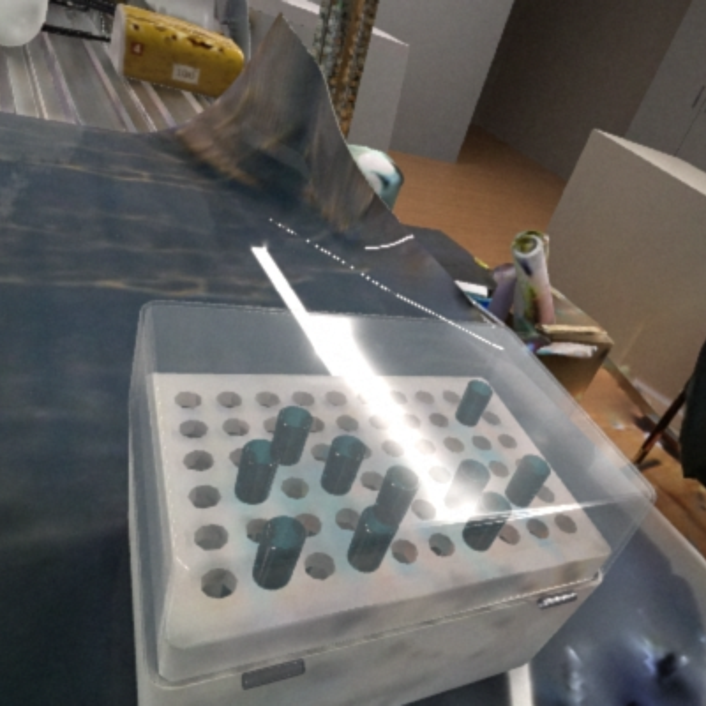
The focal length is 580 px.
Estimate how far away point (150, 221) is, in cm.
35.3
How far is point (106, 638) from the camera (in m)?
0.15
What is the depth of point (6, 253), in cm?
27.7
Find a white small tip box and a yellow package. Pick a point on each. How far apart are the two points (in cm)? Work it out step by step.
White small tip box: at (458, 489), depth ≈ 12.6 cm
Yellow package: at (209, 75), depth ≈ 60.7 cm
Offset in the image plane ≈ 40.5 cm
Depth offset = 60.7 - 12.6 = 48.1 cm
Total distance = √(offset in the image plane² + depth offset²) = √(40.5² + 48.1²) = 62.9 cm
